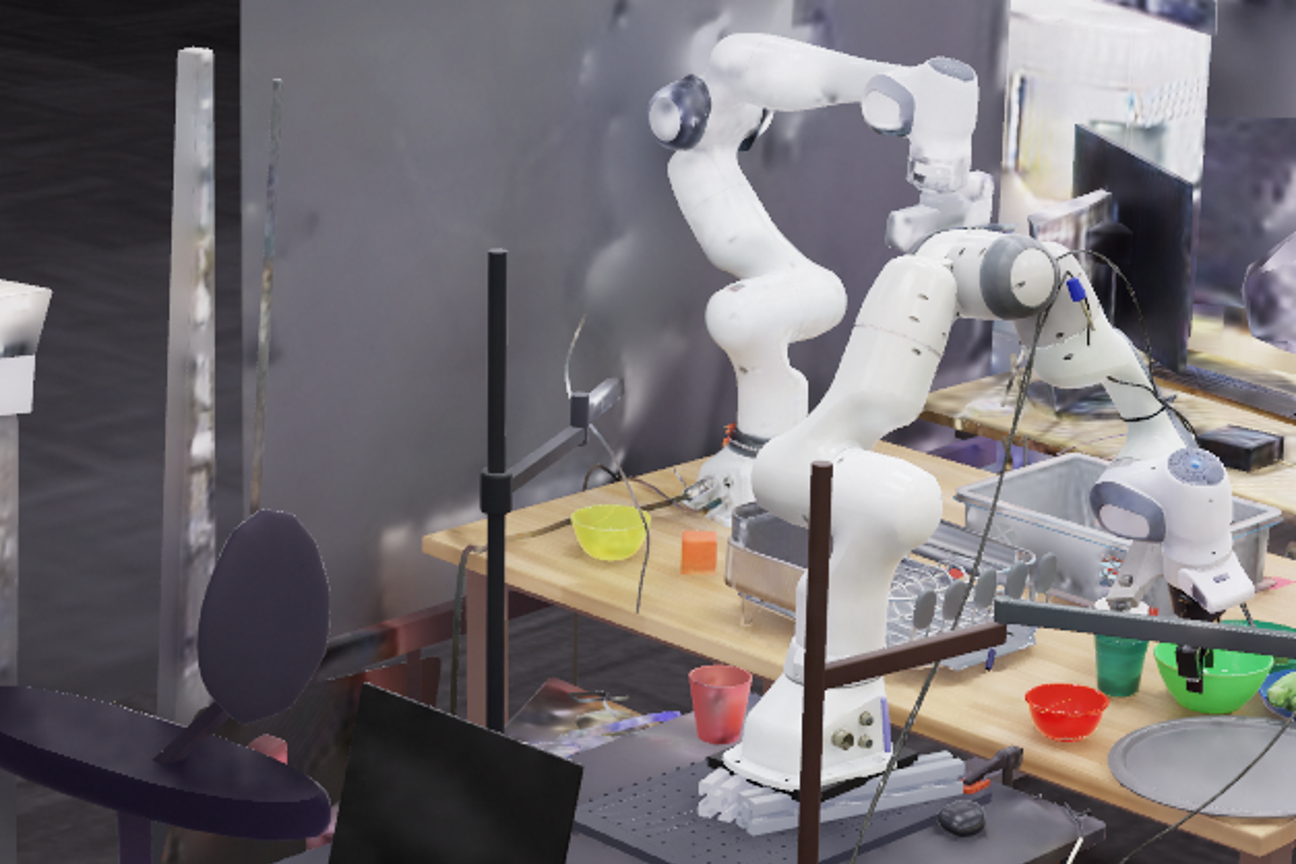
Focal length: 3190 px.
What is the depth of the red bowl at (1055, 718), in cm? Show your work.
Actual size ≈ 9.5 cm
Edge pixels: (1029, 712), (1103, 712)
Size in the image = 1103 − 1029 = 74 px
Depth = focal length × actual size / size in the image = 3190 × 9.5 / 74 = 409.5 cm
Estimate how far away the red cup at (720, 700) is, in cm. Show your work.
Actual size ≈ 10.8 cm
Edge pixels: (720, 665), (720, 743)
Size in the image = 743 − 665 = 78 px
Depth = focal length × actual size / size in the image = 3190 × 10.8 / 78 = 441.7 cm
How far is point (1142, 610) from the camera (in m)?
4.439
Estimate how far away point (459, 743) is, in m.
3.574
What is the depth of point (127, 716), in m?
4.910
